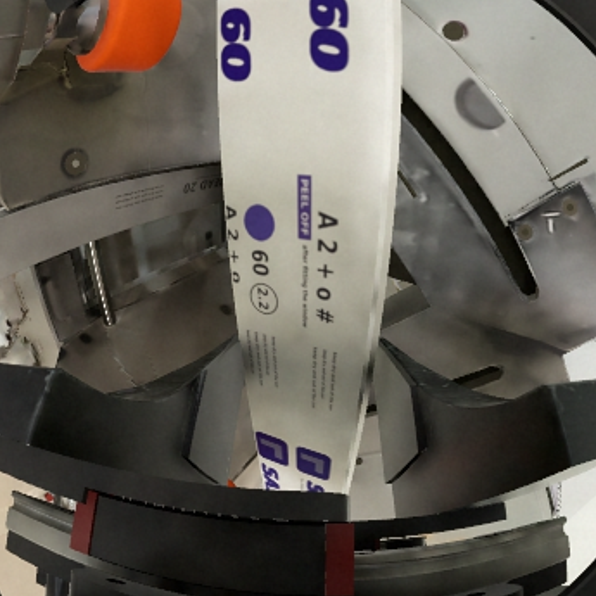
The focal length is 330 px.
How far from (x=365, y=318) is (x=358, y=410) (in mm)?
45

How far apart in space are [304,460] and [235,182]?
141mm

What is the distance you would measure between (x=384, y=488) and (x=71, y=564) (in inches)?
12.56

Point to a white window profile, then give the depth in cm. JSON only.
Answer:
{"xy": [299, 208], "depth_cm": 10.1}

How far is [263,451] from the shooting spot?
6.89 inches

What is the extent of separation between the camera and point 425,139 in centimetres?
16.0

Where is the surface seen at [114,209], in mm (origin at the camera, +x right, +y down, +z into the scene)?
(-153, -76, 239)

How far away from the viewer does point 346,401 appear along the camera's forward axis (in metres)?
0.129

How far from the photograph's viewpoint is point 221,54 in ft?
0.280

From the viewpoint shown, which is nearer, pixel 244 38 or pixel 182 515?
pixel 182 515

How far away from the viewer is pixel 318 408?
138 mm

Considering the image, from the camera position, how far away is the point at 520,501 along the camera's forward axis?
0.199 m

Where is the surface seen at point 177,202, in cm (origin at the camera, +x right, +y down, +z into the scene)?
(-11.8, -9.5, 29.8)

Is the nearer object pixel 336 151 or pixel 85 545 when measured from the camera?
pixel 85 545

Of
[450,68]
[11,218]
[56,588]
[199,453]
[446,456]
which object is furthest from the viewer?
[11,218]

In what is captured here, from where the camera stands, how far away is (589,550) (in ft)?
2.486

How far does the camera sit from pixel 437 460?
6.9cm

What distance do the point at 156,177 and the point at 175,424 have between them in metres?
0.251
